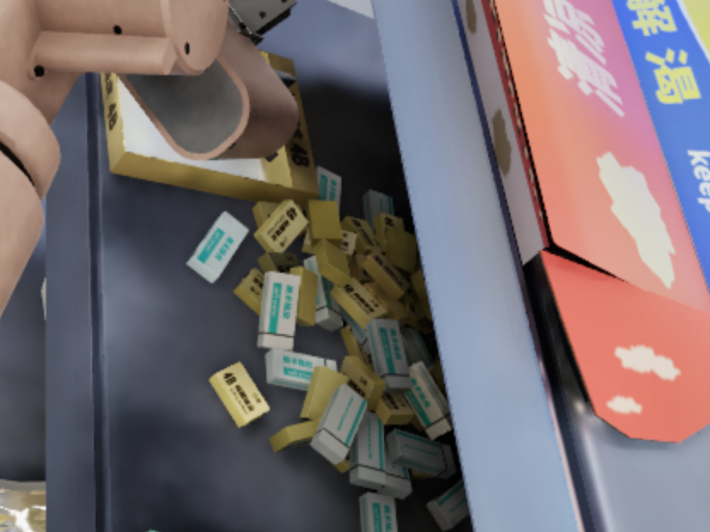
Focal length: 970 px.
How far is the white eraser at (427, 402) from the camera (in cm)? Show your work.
Real size ≈ 5.0 cm
Opposite edges: (407, 369), (445, 431)
Size in pixels = √((445 - 407)² + (431 - 369)²) = 73 px
Distance = focal length × real size / size in pixels = 970 × 5.0 / 73 = 66.4 cm
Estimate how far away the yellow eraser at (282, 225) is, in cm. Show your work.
Real size ≈ 3.9 cm
Opposite edges: (263, 248), (298, 209)
Size in pixels = √((298 - 263)² + (248 - 209)²) = 52 px
Distance = focal length × real size / size in pixels = 970 × 3.9 / 52 = 72.8 cm
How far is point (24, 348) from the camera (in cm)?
96.7
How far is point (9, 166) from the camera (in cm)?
30.0
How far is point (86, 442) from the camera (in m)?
0.56
